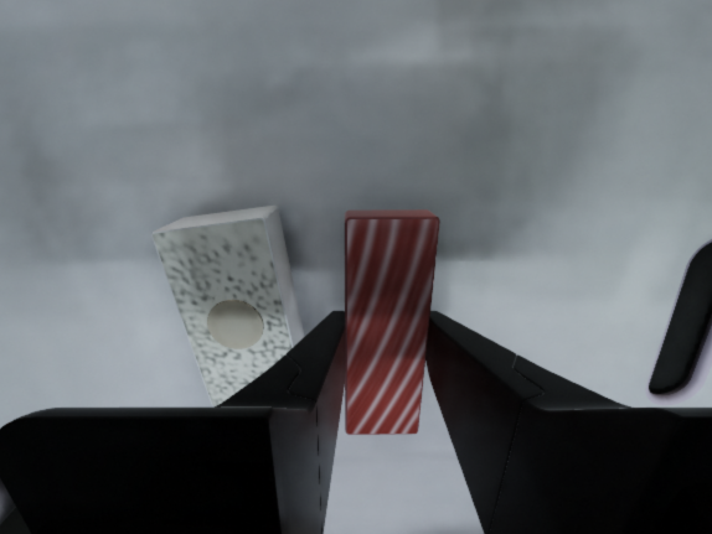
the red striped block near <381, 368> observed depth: 103 millimeters
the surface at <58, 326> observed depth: 136 millimeters
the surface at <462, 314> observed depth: 142 millimeters
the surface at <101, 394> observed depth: 149 millimeters
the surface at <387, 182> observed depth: 122 millimeters
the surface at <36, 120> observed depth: 110 millimeters
